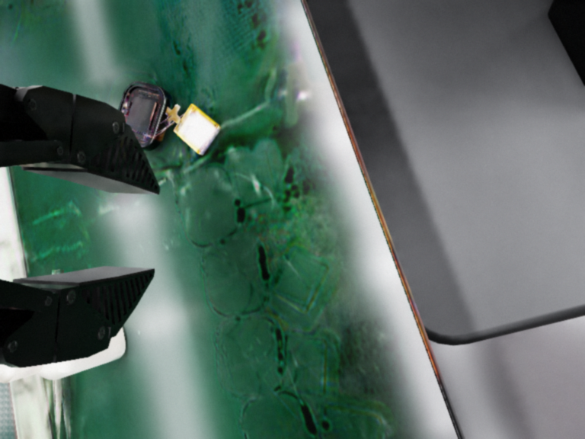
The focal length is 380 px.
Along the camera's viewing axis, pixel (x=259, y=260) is 9 inches out.
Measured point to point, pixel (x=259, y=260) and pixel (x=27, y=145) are 6 inches apart.
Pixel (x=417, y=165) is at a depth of 20 inches.
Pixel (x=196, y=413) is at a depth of 10 inches.
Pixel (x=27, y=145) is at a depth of 4 inches.
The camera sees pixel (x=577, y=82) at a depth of 18 inches.
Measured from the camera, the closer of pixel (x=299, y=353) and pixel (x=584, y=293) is pixel (x=299, y=353).
